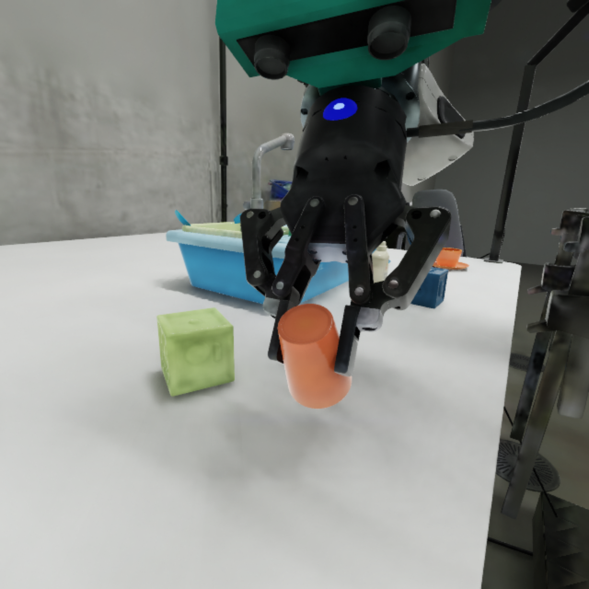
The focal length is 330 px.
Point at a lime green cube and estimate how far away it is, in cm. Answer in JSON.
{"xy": [203, 354], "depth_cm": 27.5}
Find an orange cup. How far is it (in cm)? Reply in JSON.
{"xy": [318, 339], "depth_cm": 16.9}
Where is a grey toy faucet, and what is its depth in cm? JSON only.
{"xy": [285, 140], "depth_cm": 72.0}
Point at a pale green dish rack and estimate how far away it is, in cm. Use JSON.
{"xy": [217, 230], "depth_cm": 52.0}
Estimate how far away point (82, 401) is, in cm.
26.3
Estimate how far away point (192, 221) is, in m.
1.457
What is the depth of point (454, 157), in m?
0.261
